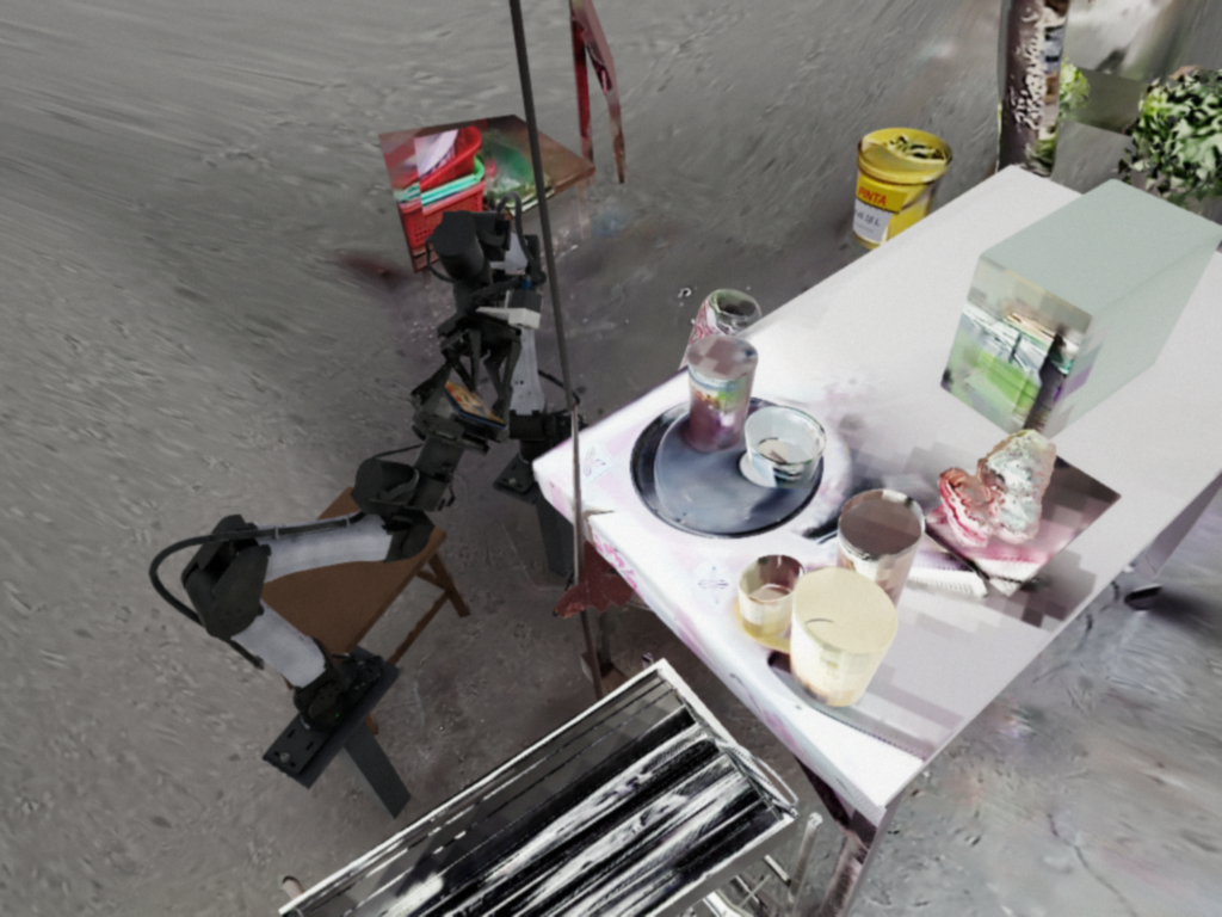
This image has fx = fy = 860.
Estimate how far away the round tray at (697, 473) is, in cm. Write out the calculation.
Real span ≈ 26.5 cm
Opposite edges: (633, 446), (801, 513)
Span in pixels = √((801 − 633)² + (513 − 446)²) = 181 px
Depth = focal length × real span / span in pixels = 860 × 26.5 / 181 = 125.9 cm
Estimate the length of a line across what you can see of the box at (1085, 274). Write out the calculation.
Real span ≈ 39.2 cm
Opposite edges: (1002, 429), (1133, 186)
Span in pixels = √((1133 − 1002)² + (429 − 186)²) = 276 px
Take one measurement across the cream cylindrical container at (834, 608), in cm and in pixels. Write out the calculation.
Real span ≈ 10.3 cm
Opposite edges: (792, 614), (882, 659)
Span in pixels = √((882 − 792)² + (659 − 614)²) = 101 px
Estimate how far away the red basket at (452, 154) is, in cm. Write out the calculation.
Real span ≈ 19.4 cm
Opposite edges: (418, 183), (484, 174)
Span in pixels = √((484 − 418)² + (183 − 174)²) = 67 px
Depth = focal length × real span / span in pixels = 860 × 19.4 / 67 = 249.0 cm
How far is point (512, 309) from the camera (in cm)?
110.5
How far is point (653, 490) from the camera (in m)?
1.24
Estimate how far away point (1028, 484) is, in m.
1.09
